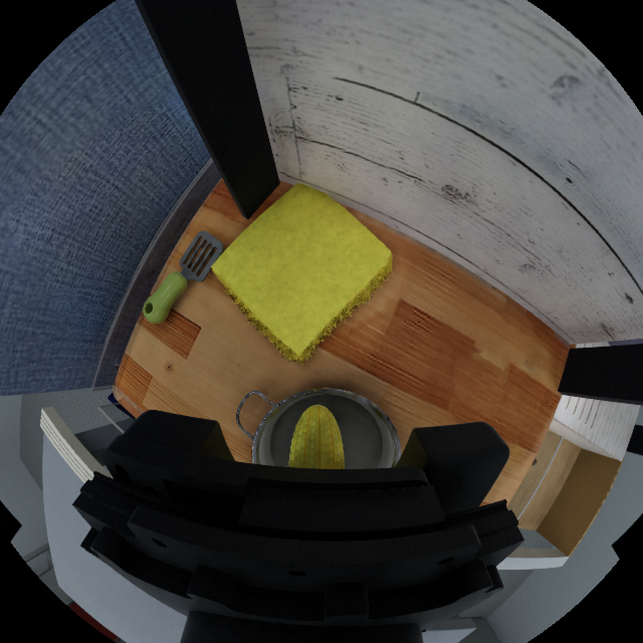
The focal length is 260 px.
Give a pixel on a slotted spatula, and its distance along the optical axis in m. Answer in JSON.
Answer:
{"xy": [164, 294], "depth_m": 0.182}

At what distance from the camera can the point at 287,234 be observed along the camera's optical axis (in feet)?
0.636

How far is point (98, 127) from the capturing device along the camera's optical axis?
0.091 metres

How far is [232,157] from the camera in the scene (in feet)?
0.431

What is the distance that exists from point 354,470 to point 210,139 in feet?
0.494

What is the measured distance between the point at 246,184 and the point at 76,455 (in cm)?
33.7

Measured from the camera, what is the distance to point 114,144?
4.37 inches

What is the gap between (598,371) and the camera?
135mm

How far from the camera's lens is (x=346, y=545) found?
0.024 meters

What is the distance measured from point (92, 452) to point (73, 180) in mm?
340

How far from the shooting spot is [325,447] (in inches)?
5.23

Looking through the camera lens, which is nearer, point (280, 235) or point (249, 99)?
point (249, 99)

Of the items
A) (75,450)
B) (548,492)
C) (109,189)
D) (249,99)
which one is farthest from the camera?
(548,492)

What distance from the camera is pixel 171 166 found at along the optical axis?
17.5cm

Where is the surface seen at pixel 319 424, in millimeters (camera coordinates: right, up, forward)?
(-1, -59, 142)

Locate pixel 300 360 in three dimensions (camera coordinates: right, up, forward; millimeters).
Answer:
(-15, -28, 188)

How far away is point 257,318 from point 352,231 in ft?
0.321

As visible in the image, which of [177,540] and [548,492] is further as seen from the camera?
[548,492]

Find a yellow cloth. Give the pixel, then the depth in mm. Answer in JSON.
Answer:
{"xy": [306, 259], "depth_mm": 192}
